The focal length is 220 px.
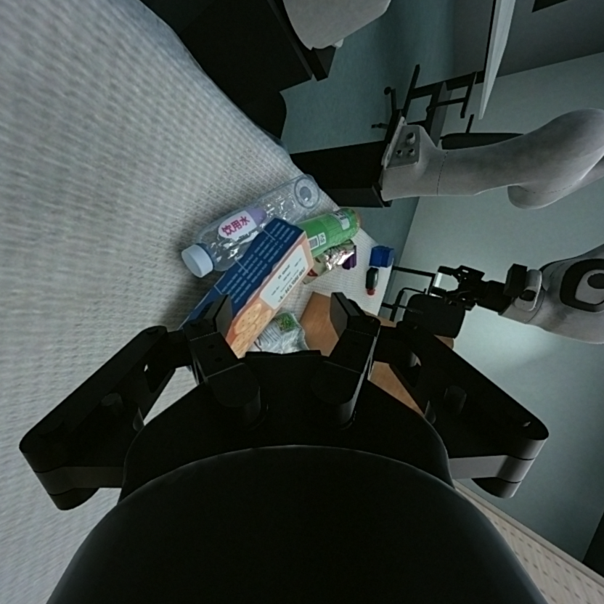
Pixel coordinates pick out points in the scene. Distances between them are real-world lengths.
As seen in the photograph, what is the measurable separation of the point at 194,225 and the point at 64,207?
112 millimetres

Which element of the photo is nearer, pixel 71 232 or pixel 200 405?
pixel 200 405

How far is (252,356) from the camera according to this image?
0.089 m

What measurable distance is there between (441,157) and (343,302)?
2.153ft

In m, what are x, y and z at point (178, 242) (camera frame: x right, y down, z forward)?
(-0.147, -0.073, 0.236)

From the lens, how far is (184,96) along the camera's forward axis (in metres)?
0.194

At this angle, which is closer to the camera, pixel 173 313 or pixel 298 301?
pixel 173 313

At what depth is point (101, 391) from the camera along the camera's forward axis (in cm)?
6.6

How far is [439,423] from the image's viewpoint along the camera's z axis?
0.075 m

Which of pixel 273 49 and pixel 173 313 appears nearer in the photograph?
pixel 173 313

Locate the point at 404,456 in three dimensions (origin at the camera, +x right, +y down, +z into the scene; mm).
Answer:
(23, 36, 58)

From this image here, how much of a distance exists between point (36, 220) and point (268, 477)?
9.73 inches

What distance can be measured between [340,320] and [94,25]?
0.930ft

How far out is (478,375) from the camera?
0.084 m

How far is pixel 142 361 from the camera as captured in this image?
0.082m

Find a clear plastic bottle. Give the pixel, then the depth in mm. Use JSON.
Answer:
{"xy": [239, 229], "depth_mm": 238}

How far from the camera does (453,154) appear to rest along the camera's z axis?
56.0 cm

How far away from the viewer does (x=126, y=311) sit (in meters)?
0.215
